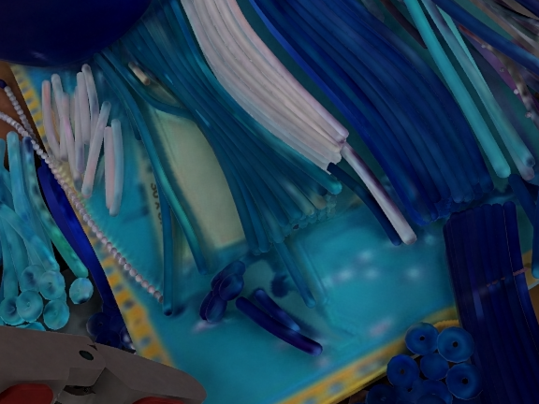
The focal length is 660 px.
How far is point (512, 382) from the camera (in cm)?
26.5
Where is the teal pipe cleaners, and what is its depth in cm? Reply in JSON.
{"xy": [277, 188], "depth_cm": 34.3}
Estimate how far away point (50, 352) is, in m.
0.228
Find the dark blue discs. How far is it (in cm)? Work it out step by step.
Location: (446, 352)
Endpoints: (434, 327), (458, 398)
Apparent size = √((458 - 434)² + (398 - 327)²) = 75 px
True size ≈ 3.1 cm
Depth = focal length × true size / apparent size = 660 × 3.1 / 75 = 27.3 cm
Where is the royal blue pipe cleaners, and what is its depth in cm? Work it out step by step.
Location: (347, 54)
Endpoints: (335, 104), (411, 46)
Apparent size = √((411 - 335)² + (104 - 46)²) = 96 px
True size ≈ 5.2 cm
Depth = focal length × true size / apparent size = 660 × 5.2 / 96 = 35.8 cm
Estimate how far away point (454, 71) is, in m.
0.350
